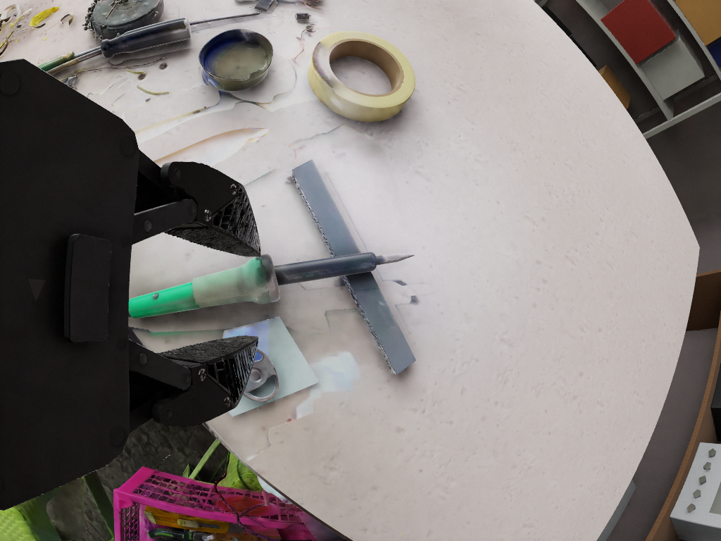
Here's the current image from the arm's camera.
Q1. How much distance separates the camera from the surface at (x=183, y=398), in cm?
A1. about 10.8 centimeters

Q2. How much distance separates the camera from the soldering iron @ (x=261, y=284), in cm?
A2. about 21.2 centimeters

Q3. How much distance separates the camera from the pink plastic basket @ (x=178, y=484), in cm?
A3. about 43.2 centimeters

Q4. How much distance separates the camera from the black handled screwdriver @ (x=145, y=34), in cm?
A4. about 22.3 centimeters

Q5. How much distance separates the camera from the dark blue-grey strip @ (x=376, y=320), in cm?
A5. about 25.1 centimeters

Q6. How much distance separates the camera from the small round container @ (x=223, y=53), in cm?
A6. about 25.7 centimeters

